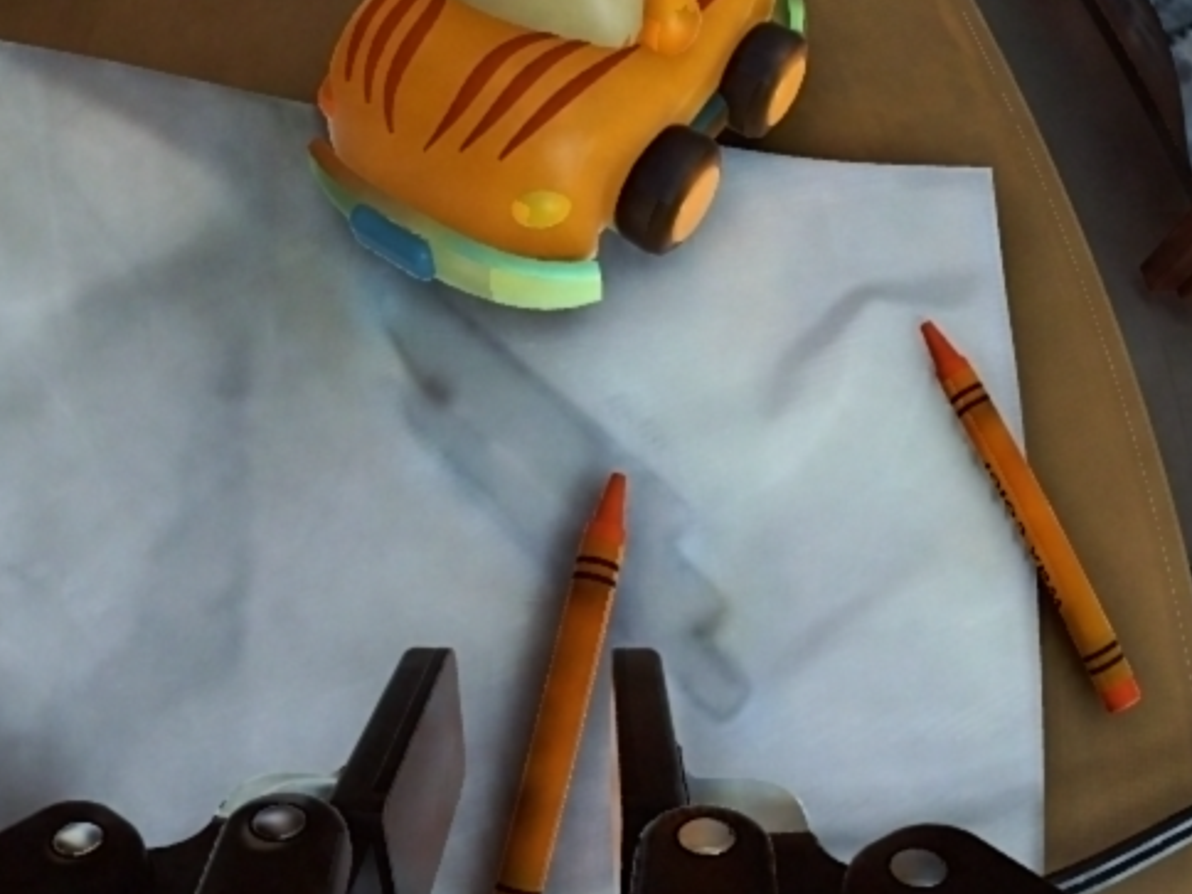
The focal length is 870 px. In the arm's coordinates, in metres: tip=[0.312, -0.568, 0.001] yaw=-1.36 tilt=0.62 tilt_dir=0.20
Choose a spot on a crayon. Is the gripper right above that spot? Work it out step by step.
Crayon: at (572, 685)
Where the gripper would land: (545, 720)
Gap right in the image ≈ 0.005 m
Gap up in the image ≈ 0.005 m
Image right, in the arm's axes = (cos(yaw), sin(yaw)) = (cos(-1.36), sin(-1.36)) = (0.209, -0.978)
Image up, in the arm's axes = (-sin(yaw), cos(yaw)) = (0.978, 0.209)
Move = gap right * image right + gap up * image up = 0.005 * (0.209, -0.978) + 0.005 * (0.978, 0.209) = (0.006, -0.004) m
New position = tip + move = (0.312, -0.568) + (0.006, -0.004) = (0.318, -0.572) m
Distance to move = sqrt(0.006^2 + (-0.004)^2) = 0.007 m
Lined up (within 0.02 m)? 0.007 < 0.02, so yes
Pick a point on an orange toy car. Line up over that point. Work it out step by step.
Orange toy car: at (562, 55)
Where the gripper would land: (545, 720)
Gap right in the image ≈ 0.003 m
Gap up in the image ≈ 0.110 m
Image right, in the arm's axes = (cos(yaw), sin(yaw)) = (cos(-1.36), sin(-1.36)) = (0.209, -0.978)
Image up, in the arm's axes = (-sin(yaw), cos(yaw)) = (0.978, 0.209)
Move = gap right * image right + gap up * image up = 0.003 * (0.209, -0.978) + 0.110 * (0.978, 0.209) = (0.108, 0.020) m
New position = tip + move = (0.312, -0.568) + (0.108, 0.020) = (0.420, -0.548) m
Distance to move = sqrt(0.108^2 + 0.020^2) = 0.110 m
Lined up before the move (within 0.02 m)? 0.110 >= 0.02, so no
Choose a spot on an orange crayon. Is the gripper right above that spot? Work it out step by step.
Orange crayon: at (986, 417)
Where the gripper would land: (545, 720)
Gap right in the image ≈ 0.089 m
Gap up in the image ≈ 0.056 m
Image right, in the arm's axes = (cos(yaw), sin(yaw)) = (cos(-1.36), sin(-1.36)) = (0.209, -0.978)
Image up, in the arm's axes = (-sin(yaw), cos(yaw)) = (0.978, 0.209)
Move = gap right * image right + gap up * image up = 0.089 * (0.209, -0.978) + 0.056 * (0.978, 0.209) = (0.073, -0.075) m
New position = tip + move = (0.312, -0.568) + (0.073, -0.075) = (0.385, -0.643) m
Distance to move = sqrt(0.073^2 + (-0.075)^2) = 0.105 m
Lined up (within 0.02 m)? 0.105 >= 0.02, so no
